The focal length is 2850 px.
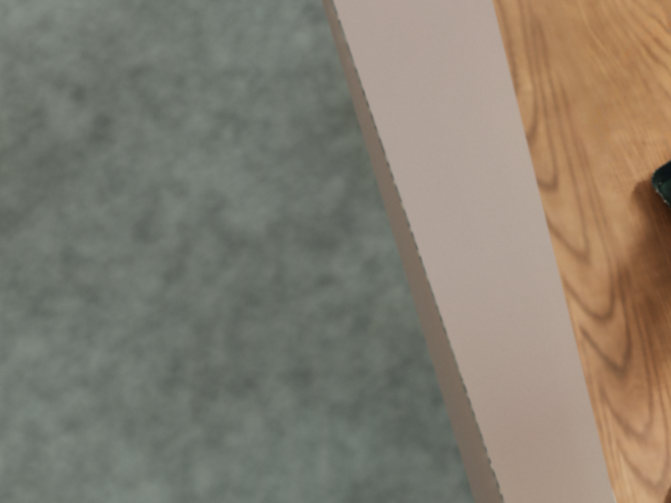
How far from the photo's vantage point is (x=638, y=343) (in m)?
4.292

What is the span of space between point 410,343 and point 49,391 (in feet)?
2.211

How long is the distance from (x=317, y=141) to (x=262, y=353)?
0.440m

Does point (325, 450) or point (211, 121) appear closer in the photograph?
point (325, 450)

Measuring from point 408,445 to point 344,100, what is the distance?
0.724 m

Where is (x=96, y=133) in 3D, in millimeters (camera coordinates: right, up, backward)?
(-460, 226, -5482)

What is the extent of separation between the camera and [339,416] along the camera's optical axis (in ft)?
16.857

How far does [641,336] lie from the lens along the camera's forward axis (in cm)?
429.6

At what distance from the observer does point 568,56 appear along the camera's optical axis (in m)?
4.526

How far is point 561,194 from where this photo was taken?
442.3 cm

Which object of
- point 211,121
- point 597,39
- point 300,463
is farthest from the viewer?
point 211,121

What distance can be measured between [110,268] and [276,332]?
354 mm

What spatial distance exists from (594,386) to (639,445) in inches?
4.66

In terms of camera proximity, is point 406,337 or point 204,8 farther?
point 204,8

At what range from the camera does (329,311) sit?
205.98 inches

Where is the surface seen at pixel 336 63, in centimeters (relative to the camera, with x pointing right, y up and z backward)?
(0.1, 36.0, -545.7)

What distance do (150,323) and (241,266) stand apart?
198 millimetres

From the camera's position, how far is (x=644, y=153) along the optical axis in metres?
4.428

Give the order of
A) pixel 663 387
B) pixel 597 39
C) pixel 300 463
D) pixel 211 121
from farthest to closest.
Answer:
pixel 211 121, pixel 300 463, pixel 597 39, pixel 663 387

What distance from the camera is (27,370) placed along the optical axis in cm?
528.7

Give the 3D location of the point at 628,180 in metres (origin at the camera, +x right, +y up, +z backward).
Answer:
(0.454, 0.110, -4.413)

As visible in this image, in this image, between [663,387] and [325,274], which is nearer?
[663,387]

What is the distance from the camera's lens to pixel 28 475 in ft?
17.043
